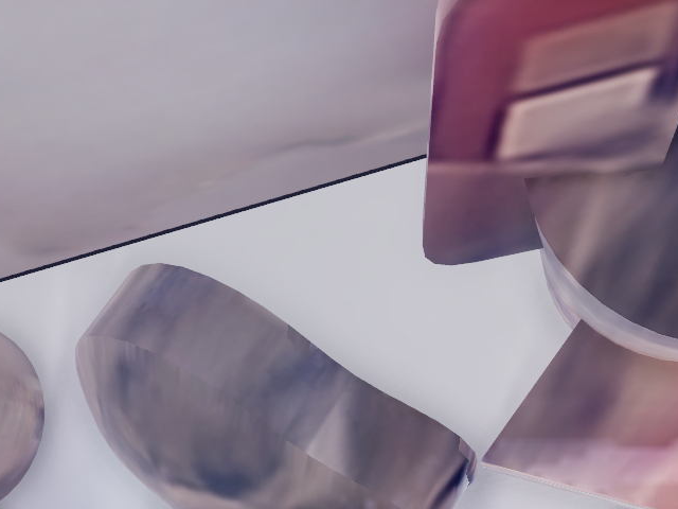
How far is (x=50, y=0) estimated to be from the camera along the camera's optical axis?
0.860 ft

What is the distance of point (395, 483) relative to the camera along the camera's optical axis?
1.208 ft

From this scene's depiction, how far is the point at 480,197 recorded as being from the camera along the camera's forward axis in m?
0.304

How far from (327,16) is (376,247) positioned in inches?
5.14

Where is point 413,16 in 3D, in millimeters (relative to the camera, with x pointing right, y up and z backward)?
(19, 62, -319)

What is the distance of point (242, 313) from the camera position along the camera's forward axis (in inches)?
14.53

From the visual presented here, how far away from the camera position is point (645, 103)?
0.269 meters

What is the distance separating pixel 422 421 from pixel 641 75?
0.502ft

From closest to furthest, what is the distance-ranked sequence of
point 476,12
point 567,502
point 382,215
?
point 476,12 < point 567,502 < point 382,215

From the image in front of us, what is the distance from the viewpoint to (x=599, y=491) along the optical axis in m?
0.342

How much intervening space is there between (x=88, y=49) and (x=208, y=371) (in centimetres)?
11.1

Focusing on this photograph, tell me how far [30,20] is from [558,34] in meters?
0.114

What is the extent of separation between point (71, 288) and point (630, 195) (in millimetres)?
219

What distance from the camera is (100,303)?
43.1 centimetres

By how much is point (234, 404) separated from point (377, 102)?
10.1cm

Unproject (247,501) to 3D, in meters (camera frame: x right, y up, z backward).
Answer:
(-0.028, -0.075, -0.371)

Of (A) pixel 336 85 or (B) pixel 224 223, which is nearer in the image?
(A) pixel 336 85

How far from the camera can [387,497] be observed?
1.200ft

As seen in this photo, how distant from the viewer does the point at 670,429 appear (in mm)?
343

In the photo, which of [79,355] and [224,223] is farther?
[224,223]

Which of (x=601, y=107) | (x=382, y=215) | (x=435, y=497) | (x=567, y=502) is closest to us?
(x=601, y=107)

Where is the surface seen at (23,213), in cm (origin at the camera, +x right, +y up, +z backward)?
(-9.9, 1.3, -38.5)

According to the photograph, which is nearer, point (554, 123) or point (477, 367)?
point (554, 123)
